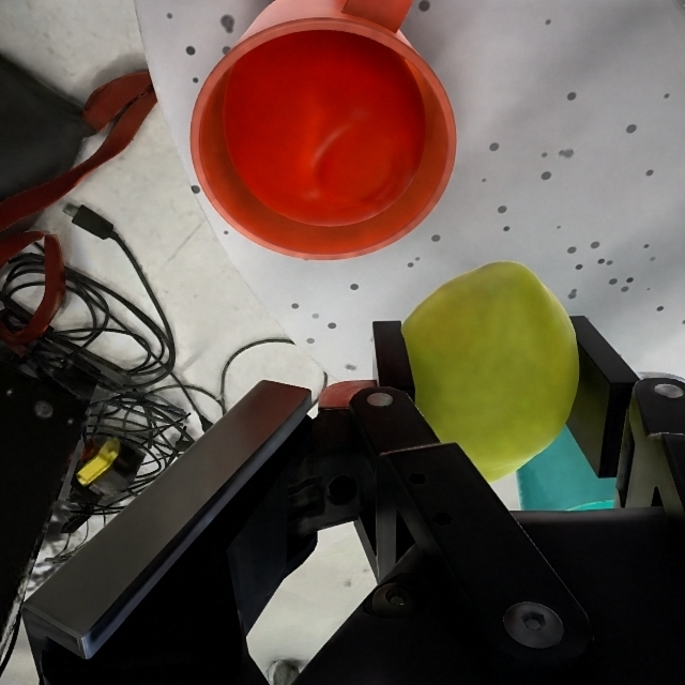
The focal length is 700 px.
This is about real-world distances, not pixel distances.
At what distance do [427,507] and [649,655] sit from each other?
2.9 cm

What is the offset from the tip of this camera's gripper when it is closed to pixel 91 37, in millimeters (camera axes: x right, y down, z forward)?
(-294, -319, 562)

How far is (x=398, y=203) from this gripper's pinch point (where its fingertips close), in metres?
0.040

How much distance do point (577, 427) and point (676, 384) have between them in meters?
0.031

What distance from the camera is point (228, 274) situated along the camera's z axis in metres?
0.958

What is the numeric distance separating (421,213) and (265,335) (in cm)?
88.4

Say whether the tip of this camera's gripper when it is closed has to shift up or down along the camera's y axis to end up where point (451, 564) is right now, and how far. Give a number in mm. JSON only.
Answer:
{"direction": "down", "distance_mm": 24}

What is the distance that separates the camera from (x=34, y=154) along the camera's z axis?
29.07 inches

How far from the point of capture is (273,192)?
154mm

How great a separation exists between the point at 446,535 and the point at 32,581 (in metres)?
1.719

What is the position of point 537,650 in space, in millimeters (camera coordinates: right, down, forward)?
(19, 30, 69)

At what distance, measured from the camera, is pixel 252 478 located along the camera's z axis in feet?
0.352

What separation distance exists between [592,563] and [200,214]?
850 millimetres

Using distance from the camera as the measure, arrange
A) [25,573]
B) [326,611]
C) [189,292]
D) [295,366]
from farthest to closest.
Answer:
[326,611]
[295,366]
[189,292]
[25,573]

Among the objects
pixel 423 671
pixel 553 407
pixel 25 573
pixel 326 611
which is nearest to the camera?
pixel 423 671

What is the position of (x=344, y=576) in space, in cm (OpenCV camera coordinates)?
(0.4, 52.4, 157.1)

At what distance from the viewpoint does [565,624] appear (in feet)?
0.235

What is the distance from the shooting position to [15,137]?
70.2 centimetres

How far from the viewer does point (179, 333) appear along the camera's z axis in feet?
3.393

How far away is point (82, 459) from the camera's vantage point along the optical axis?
1.110 metres

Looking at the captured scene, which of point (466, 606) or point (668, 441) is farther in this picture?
point (668, 441)

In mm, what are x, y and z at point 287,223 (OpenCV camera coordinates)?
(-14, -30, 178)

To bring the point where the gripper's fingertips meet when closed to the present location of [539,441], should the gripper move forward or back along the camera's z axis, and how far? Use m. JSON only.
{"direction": "back", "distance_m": 0.031}

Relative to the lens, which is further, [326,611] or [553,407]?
[326,611]

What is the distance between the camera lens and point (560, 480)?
0.219 metres

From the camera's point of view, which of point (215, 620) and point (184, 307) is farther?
point (184, 307)

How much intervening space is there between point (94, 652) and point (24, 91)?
784mm
